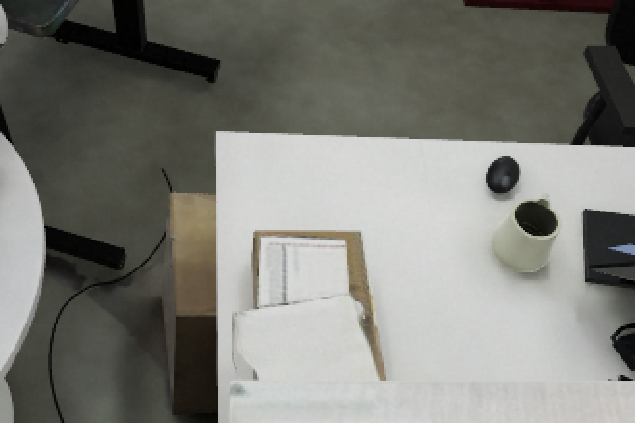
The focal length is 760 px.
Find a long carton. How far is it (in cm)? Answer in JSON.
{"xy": [354, 265], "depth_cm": 120.6}
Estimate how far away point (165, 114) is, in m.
2.508
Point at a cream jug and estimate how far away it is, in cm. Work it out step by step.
Location: (529, 240)
Edges: (505, 264), (551, 208)
Apparent size = √((551 − 505)² + (264 − 208)²) = 72 px
Physical size ≈ 12.3 cm
Depth = focal length × physical size / apparent size = 760 × 12.3 / 72 = 129.8 cm
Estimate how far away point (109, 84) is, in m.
2.576
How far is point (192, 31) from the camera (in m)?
2.773
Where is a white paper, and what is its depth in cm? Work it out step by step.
Location: (292, 279)
Edges: (258, 269), (346, 269)
Apparent size = 346 − 258 = 88 px
Physical size ≈ 13.8 cm
Depth = focal length × physical size / apparent size = 760 × 13.8 / 88 = 119.2 cm
